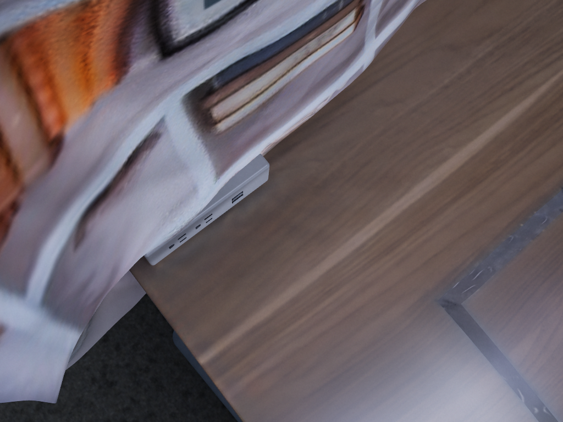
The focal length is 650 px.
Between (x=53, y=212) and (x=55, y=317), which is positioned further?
(x=55, y=317)

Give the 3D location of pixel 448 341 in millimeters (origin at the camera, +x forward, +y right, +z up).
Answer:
(609, 156, -122)

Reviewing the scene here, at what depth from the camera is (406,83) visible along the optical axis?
67.2 centimetres

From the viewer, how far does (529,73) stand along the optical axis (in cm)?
68.5

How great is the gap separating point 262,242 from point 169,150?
0.174 m

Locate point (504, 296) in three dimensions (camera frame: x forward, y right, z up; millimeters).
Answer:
(623, 214, -82)

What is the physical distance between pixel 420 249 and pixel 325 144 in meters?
0.139

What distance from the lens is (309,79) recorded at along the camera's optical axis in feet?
1.830

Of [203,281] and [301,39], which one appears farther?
[203,281]

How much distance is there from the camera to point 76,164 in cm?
36.9

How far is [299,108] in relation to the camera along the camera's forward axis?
581mm

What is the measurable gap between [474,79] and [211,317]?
14.31 inches

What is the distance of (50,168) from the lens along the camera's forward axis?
34.7 centimetres

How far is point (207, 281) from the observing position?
608 millimetres

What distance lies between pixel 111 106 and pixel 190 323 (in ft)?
0.906

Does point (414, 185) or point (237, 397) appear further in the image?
point (414, 185)

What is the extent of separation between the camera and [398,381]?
1.958 feet
